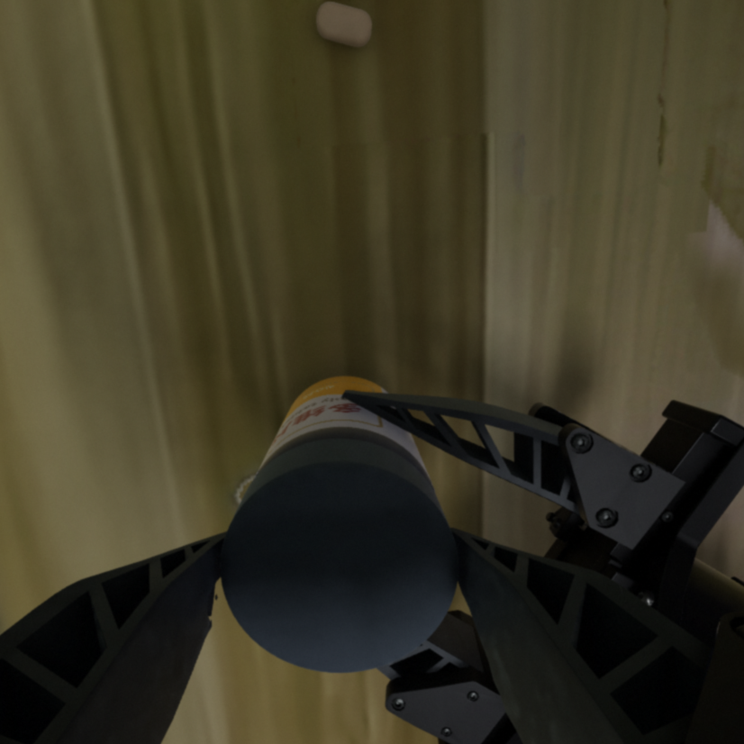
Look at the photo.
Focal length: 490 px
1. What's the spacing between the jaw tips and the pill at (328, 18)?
Approximately 6.7 in.
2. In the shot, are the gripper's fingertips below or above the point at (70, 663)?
Above.
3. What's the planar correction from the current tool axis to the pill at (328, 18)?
Left by 0.2 in / up by 5.7 in.
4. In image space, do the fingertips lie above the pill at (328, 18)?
No.
